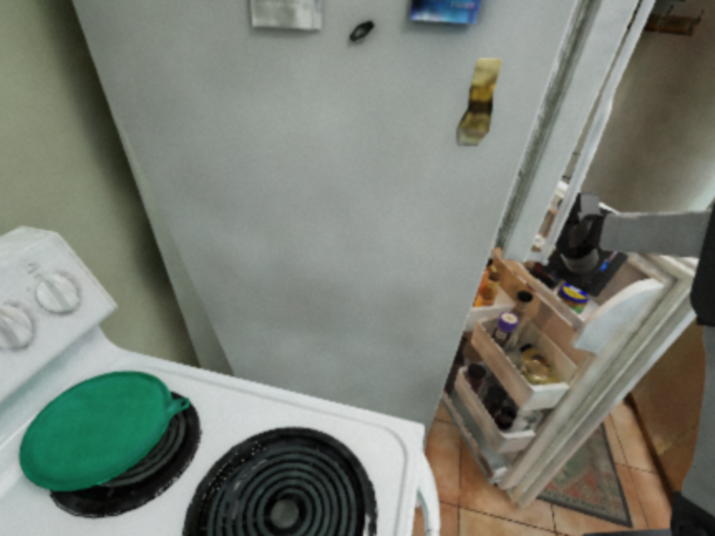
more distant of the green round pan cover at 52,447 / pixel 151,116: pixel 151,116
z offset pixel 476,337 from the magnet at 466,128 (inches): 22
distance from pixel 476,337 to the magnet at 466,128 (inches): 29
